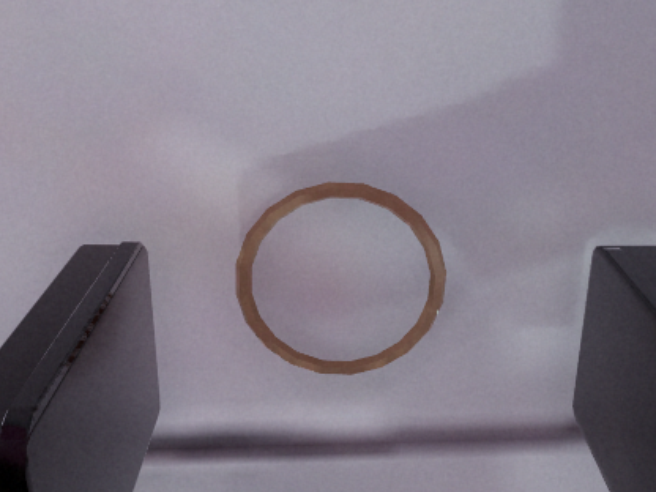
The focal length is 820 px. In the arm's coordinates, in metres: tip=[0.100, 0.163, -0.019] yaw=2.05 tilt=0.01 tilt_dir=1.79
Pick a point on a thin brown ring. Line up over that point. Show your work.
Thin brown ring: at (431, 245)
Going straight down, the gripper lands at: (361, 284)
Gap right in the image ≈ 0.008 m
Gap up in the image ≈ 0.007 m
Image right, in the arm's axes = (cos(yaw), sin(yaw)) = (cos(2.05), sin(2.05)) = (-0.461, 0.887)
Image up, in the arm's axes = (-sin(yaw), cos(yaw)) = (-0.887, -0.461)
Move = gap right * image right + gap up * image up = 0.008 * (-0.461, 0.887) + 0.007 * (-0.887, -0.461) = (-0.010, 0.004) m
New position = tip + move = (0.100, 0.163) + (-0.010, 0.004) = (0.090, 0.167) m
Length of the move = sqrt((-0.010)^2 + 0.004^2) = 0.011 m
Lined up before moving (within 0.02 m)? 0.011 < 0.02, so yes
